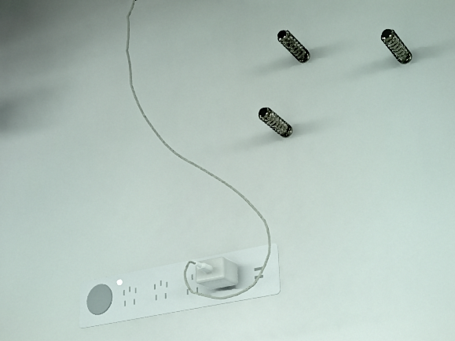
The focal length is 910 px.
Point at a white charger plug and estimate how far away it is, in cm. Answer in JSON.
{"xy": [216, 272], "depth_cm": 96.9}
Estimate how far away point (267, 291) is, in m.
0.971
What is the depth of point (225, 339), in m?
0.978
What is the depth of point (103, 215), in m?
1.113
